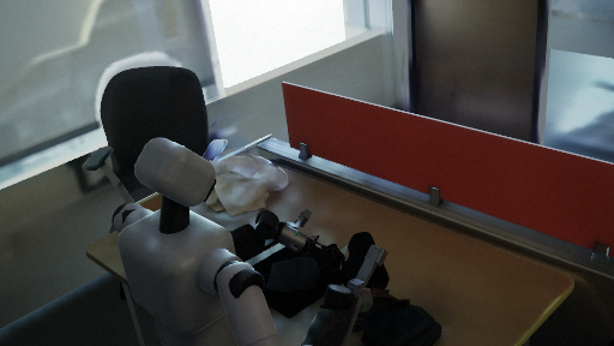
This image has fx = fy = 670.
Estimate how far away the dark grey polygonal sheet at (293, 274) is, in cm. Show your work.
True span ≈ 16.4 cm
Endpoints: (270, 274), (318, 274)
Span in pixels = 318 − 270 = 48 px
Distance from the camera = focal length × true span ÷ span in pixels = 670 × 16.4 ÷ 48 = 228.9 cm
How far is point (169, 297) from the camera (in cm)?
150.1
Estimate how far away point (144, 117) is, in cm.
331.4
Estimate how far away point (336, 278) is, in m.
2.19
